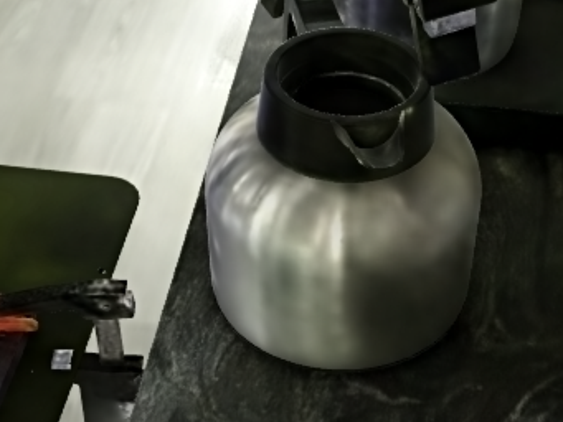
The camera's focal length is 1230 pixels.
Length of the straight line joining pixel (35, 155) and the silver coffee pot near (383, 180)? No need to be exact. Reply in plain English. The segment joining pixel (35, 155) and the silver coffee pot near (383, 180) has a length of 66 inches.
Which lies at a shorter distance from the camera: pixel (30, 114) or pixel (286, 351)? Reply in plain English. Checking pixel (30, 114) against pixel (286, 351), the one with less depth is pixel (286, 351).
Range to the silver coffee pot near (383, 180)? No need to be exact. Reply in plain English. Looking through the camera, the silver coffee pot near (383, 180) is about 26 inches away.
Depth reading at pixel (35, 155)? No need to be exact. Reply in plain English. Pixel (35, 155) has a depth from the camera of 89 inches.
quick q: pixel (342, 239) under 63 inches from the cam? Yep
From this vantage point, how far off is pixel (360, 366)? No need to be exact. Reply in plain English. Relative to the camera, pixel (360, 366) sits at a depth of 28 inches.
